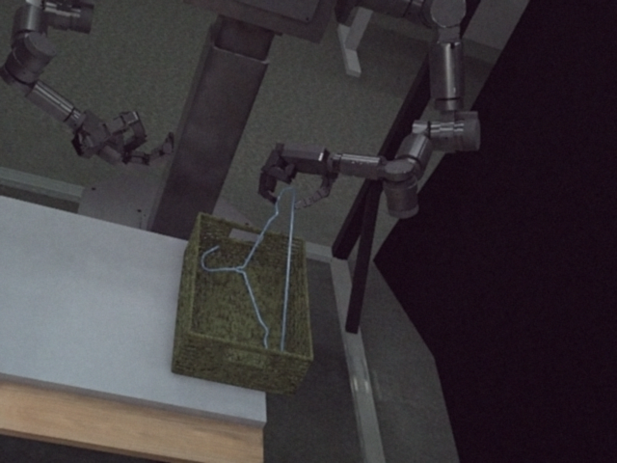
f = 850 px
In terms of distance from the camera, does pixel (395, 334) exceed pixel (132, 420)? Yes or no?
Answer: Yes
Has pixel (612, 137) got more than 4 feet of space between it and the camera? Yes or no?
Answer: Yes
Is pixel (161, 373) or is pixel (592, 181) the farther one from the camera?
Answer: Pixel (592, 181), I'd say.
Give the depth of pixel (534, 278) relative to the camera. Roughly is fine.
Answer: Around 8 feet.
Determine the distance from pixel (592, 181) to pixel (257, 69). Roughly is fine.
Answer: 3 feet or so.
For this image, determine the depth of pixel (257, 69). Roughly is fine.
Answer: Somewhere near 6 feet.
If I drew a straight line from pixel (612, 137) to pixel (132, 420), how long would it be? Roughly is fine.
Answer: That's roughly 5 feet.
